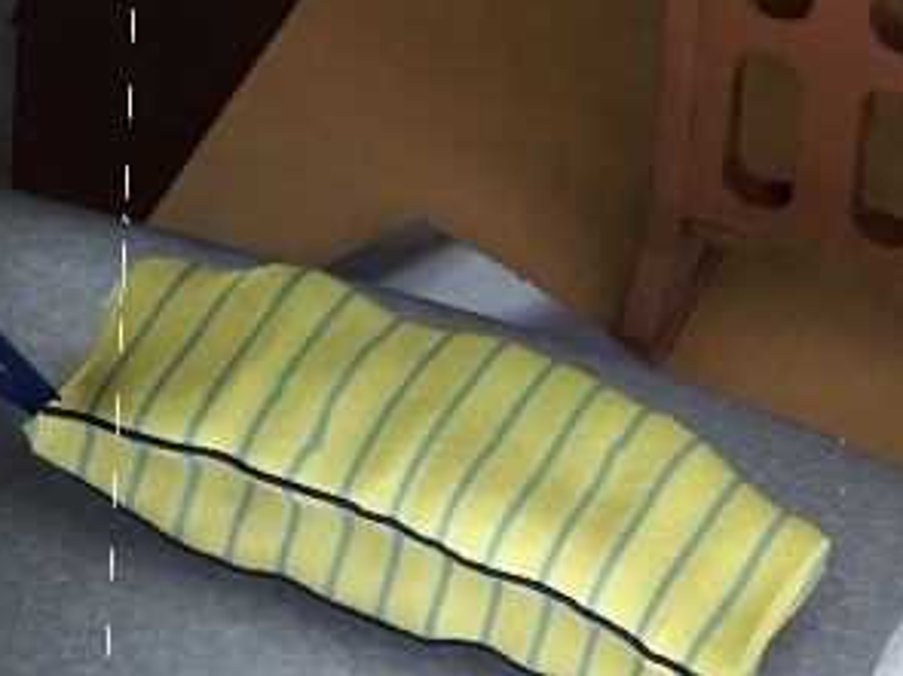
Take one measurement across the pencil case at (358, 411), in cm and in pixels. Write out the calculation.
Actual size: about 7.0 cm
Edge pixels: (291, 587), (395, 315)
Size in the image = sqrt((395 - 291)^2 + (587 - 315)^2) = 291 px
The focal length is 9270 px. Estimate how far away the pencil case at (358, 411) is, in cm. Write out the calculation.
Depth = focal length * actual size / size in the image = 9270 * 7.0 / 291 = 223.0 cm
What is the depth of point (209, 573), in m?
2.21
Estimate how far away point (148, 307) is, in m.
2.21
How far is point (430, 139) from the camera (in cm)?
248.4
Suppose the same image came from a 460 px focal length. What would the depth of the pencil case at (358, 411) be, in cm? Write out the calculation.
Depth = focal length * actual size / size in the image = 460 * 7.0 / 291 = 11.1 cm
